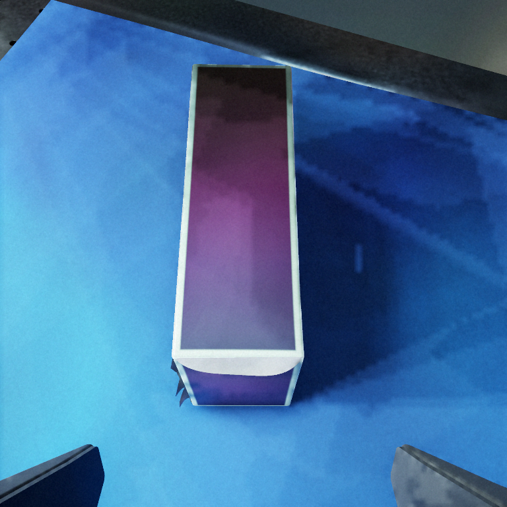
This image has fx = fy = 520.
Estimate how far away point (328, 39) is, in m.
0.300
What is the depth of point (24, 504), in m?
0.082
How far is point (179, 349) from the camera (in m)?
0.147
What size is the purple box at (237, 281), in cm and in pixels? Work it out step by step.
True size ≈ 12.6 cm
Endpoints: (237, 64), (237, 405)
Size in pixels = 405 - 64 = 341 px
